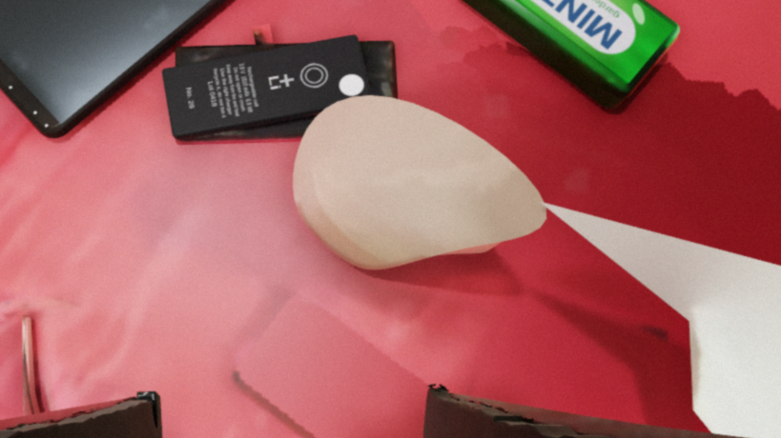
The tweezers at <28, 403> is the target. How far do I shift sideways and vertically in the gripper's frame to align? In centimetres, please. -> 11.2 centimetres to the left, 7.0 centimetres down
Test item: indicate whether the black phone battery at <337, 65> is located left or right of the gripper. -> right
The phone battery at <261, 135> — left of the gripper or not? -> yes
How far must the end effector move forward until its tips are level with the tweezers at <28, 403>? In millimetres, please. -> 140 millimetres
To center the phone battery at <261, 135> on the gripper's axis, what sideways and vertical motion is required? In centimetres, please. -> 2.0 centimetres to the left, 3.3 centimetres up
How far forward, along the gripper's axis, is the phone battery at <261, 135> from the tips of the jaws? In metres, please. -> 0.193 metres
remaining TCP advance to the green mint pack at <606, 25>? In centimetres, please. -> 19.6 centimetres
